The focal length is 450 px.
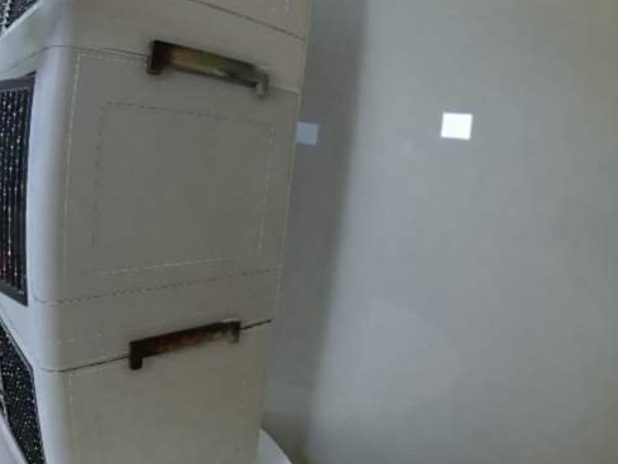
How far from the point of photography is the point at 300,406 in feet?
2.384

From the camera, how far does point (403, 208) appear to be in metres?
0.620

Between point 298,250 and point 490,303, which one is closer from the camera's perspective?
point 490,303

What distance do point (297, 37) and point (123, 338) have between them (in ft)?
1.186

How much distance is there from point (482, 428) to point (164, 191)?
549 millimetres

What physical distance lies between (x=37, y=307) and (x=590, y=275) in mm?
626

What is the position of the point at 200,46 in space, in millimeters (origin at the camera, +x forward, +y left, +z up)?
(371, 96, 169)

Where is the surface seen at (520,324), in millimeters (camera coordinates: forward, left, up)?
(556, -291, -125)

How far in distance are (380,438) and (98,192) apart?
572 millimetres

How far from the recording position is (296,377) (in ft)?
2.377

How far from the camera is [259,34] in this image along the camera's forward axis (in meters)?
0.421

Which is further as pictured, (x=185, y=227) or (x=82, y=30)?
(x=185, y=227)

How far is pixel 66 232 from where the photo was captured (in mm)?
310

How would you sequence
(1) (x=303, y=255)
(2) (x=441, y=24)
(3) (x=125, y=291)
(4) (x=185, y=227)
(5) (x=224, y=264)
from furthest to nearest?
(1) (x=303, y=255), (2) (x=441, y=24), (5) (x=224, y=264), (4) (x=185, y=227), (3) (x=125, y=291)

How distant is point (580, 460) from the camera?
1.697 feet

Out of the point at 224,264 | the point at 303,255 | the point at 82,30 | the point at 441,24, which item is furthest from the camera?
the point at 303,255

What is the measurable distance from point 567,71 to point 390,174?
291mm

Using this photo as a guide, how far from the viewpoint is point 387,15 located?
59.9 centimetres

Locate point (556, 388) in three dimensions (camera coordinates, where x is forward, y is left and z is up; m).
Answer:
(0.535, -0.352, -0.217)

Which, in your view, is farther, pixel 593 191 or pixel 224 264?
pixel 593 191

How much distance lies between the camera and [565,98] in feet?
1.649

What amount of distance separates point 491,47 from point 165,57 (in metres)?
0.432

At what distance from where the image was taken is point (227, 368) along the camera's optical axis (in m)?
0.483
